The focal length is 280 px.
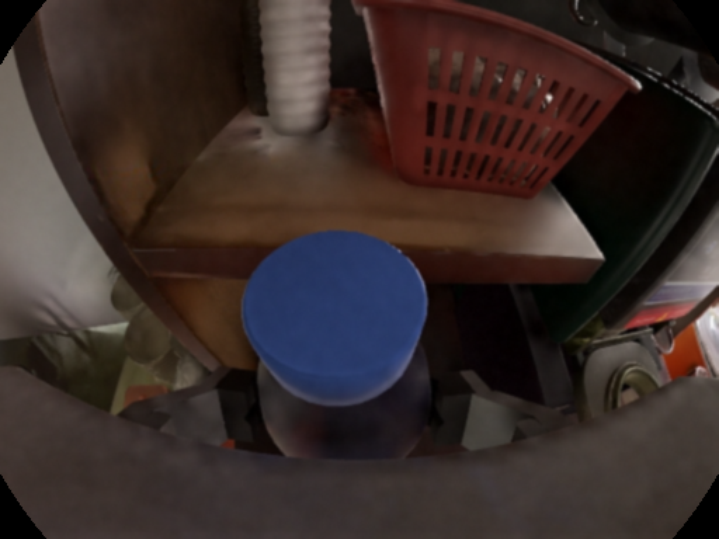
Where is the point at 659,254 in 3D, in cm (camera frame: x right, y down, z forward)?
(19.4, -1.0, 11.0)

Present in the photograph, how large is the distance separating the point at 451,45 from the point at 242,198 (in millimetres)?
138

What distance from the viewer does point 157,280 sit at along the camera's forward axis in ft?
0.51

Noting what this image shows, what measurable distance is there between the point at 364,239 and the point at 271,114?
20.9 centimetres

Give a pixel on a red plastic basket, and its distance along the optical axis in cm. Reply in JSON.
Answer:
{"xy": [479, 30], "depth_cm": 8.1}

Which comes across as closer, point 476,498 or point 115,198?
point 476,498

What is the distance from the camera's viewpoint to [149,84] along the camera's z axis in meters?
0.12

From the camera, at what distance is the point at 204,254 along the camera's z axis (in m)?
0.13

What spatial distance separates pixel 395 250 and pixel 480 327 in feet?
1.14

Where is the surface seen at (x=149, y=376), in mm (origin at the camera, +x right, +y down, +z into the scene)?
(-617, 316, 636)

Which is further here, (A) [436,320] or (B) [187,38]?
(A) [436,320]

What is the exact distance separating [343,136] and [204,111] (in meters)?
0.12

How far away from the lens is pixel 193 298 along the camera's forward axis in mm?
205

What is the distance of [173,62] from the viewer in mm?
130

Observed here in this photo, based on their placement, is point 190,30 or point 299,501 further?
point 190,30

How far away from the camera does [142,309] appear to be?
1.793 feet

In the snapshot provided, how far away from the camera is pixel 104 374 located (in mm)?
1010

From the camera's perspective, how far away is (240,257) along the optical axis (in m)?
0.14
